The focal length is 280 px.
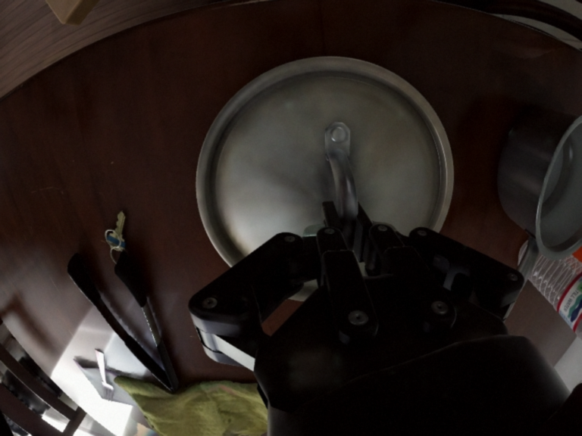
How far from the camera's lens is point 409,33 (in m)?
0.178

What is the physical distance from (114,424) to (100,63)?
3.095 ft

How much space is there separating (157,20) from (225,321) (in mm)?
235

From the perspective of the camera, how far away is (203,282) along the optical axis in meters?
0.286

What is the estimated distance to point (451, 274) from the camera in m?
0.105

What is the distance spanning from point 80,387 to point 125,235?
0.564 metres

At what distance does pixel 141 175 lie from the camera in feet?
0.756

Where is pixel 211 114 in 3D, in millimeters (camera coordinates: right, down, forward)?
(-66, -85, 209)

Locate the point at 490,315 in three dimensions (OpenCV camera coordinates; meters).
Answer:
(0.067, 0.032, 0.071)

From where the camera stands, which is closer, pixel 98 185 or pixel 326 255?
pixel 326 255

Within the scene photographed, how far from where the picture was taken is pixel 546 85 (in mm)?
184

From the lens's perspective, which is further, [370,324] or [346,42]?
[346,42]

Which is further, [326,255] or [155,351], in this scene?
[155,351]

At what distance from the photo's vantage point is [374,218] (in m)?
0.191

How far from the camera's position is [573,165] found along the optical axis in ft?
0.680

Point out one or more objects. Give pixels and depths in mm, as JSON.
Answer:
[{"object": "fork", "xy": [102, 368], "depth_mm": 376}, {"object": "keys", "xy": [116, 238], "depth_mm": 255}, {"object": "chair", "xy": [75, 421], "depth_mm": 503}]

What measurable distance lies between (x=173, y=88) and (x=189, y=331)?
0.289m

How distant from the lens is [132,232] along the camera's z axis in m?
0.258
